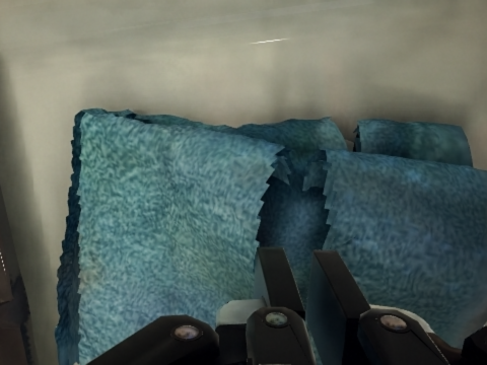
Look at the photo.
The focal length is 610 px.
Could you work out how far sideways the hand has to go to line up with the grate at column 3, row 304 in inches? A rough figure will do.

Around 4 inches to the left.

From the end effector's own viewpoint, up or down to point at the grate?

Go down.

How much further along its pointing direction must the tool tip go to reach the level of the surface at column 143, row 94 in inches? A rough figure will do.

Close to 4 inches.

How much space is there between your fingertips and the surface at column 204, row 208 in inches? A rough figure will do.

approx 2 inches

